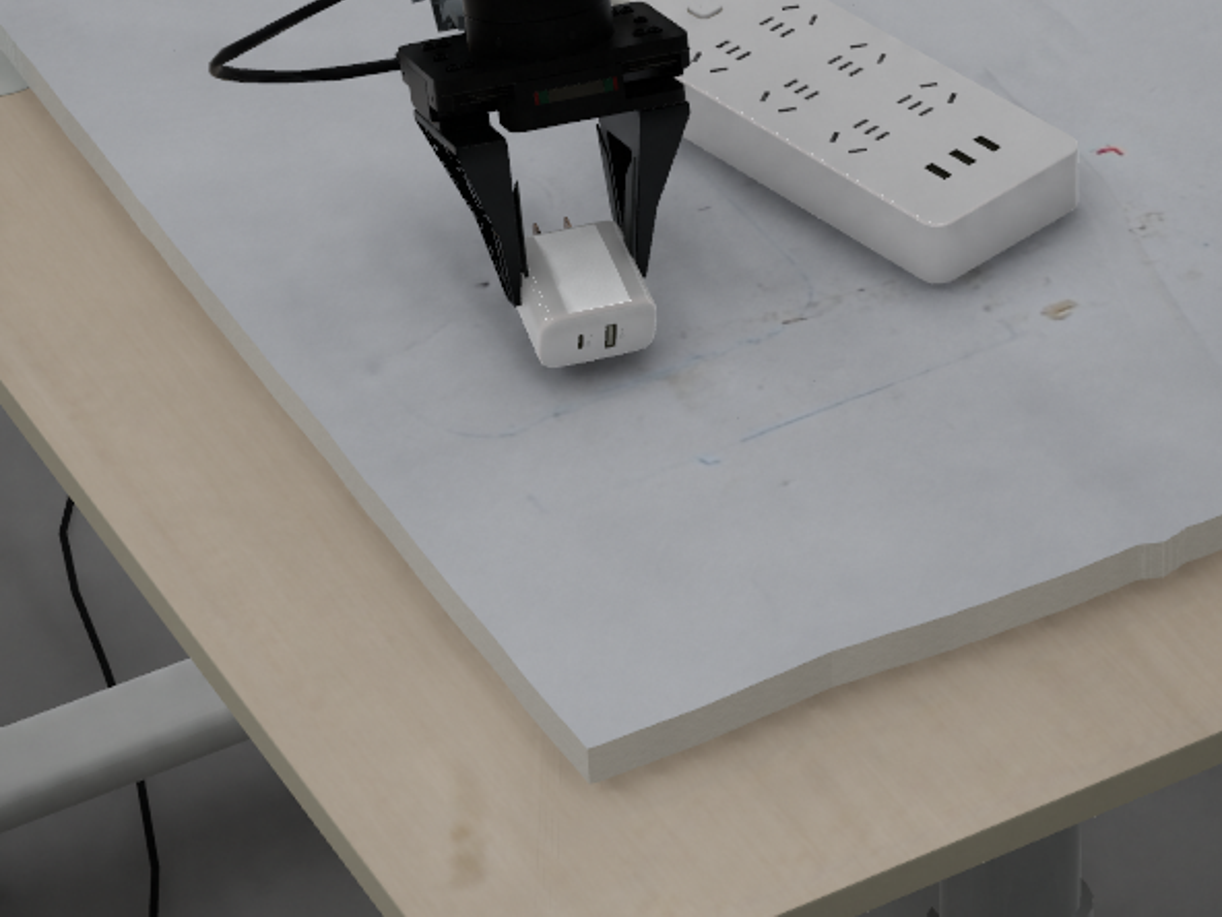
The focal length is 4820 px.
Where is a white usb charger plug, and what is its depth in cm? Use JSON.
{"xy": [591, 304], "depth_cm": 187.0}
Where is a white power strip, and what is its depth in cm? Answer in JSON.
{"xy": [962, 172], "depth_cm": 194.2}
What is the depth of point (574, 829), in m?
1.705
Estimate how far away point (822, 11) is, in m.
2.041
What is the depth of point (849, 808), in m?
1.710
